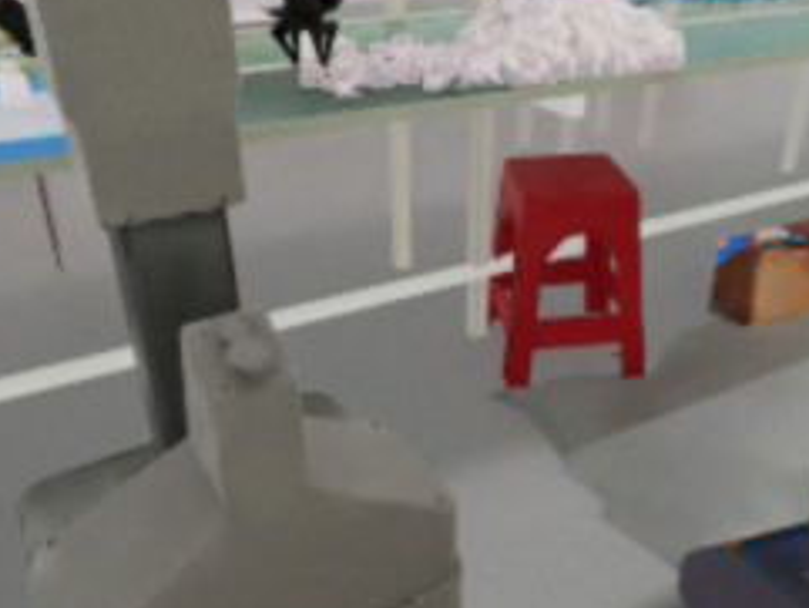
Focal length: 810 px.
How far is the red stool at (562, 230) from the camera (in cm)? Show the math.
Actual size ≈ 43.9 cm
Opposite edges: (561, 154), (566, 345)
Size in the image = sqrt((566 - 561)^2 + (345 - 154)^2) = 191 px
Distance = focal length * actual size / size in the image = 810 * 43.9 / 191 = 186.2 cm
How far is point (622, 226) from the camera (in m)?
1.742
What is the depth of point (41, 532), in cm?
112.4
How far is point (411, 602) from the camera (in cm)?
101.0
